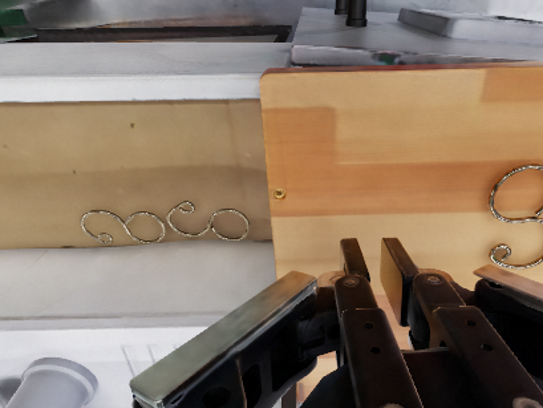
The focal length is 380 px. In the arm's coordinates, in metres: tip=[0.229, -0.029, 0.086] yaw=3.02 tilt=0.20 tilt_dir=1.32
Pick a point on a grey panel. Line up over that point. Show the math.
Grey panel: pixel (485, 32)
Spot straight below the gripper: (357, 204)
Error right in the picture ≈ 0.099 m
Error up in the picture ≈ 0.075 m
Picture right, in the arm's axes = (cos(yaw), sin(yaw)) = (cos(3.02), sin(3.02)) = (-0.993, 0.121)
Picture up, in the arm's axes = (-sin(yaw), cos(yaw)) = (-0.121, -0.993)
Move = error right × picture right + error up × picture up = 0.099 × (-0.993, 0.121) + 0.075 × (-0.121, -0.993) = (-0.107, -0.062) m
New position = tip + move = (0.229, -0.029) + (-0.107, -0.062) = (0.122, -0.091) m
Distance to move = √((-0.107)² + (-0.062)²) = 0.124 m
Lined up already (within 0.02 m)? 0.124 ≥ 0.02, so no
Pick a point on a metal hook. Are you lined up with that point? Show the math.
Metal hook: pixel (495, 213)
Spot straight below the gripper: (357, 204)
Error right in the picture ≈ 0.076 m
Error up in the picture ≈ -0.005 m
Picture right, in the arm's axes = (cos(yaw), sin(yaw)) = (cos(3.02), sin(3.02)) = (-0.993, 0.121)
Picture up, in the arm's axes = (-sin(yaw), cos(yaw)) = (-0.121, -0.993)
Move = error right × picture right + error up × picture up = 0.076 × (-0.993, 0.121) + (-0.005) × (-0.121, -0.993) = (-0.075, 0.014) m
New position = tip + move = (0.229, -0.029) + (-0.075, 0.014) = (0.154, -0.015) m
Distance to move = √((-0.075)² + 0.014²) = 0.076 m
Lined up (within 0.02 m)? 0.076 ≥ 0.02, so no
